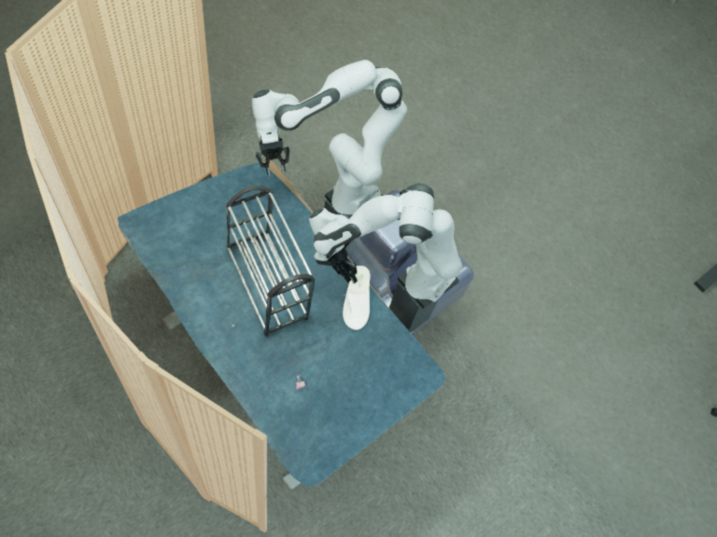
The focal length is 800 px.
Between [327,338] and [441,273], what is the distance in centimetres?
56.2

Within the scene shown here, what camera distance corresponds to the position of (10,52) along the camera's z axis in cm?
258.9

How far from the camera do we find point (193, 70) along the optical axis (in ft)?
11.753

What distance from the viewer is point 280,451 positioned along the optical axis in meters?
3.059

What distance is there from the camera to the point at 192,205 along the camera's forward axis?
3.473 meters

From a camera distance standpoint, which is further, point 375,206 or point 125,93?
point 125,93

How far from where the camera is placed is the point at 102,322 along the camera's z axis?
2.409m

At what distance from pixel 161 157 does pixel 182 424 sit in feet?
5.488

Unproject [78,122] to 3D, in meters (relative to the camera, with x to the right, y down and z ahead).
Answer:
(-1.099, -0.574, 3.162)

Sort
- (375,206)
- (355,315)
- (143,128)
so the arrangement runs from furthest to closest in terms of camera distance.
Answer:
(143,128)
(355,315)
(375,206)

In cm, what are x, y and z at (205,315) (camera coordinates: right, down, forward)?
(-61.9, 19.1, 326.3)

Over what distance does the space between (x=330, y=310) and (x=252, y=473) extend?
862 mm

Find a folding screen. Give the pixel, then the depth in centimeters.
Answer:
(99, 86), 315.1 centimeters

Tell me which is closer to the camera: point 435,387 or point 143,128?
point 435,387

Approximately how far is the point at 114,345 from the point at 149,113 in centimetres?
137.0

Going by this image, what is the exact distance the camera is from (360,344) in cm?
328.1

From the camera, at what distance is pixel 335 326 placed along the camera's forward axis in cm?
330.3

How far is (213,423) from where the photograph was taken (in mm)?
2379

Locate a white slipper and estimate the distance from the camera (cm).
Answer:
(356, 318), 330.6 cm

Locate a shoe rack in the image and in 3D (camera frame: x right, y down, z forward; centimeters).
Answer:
[309,278], at (-18.0, 3.6, 294.9)
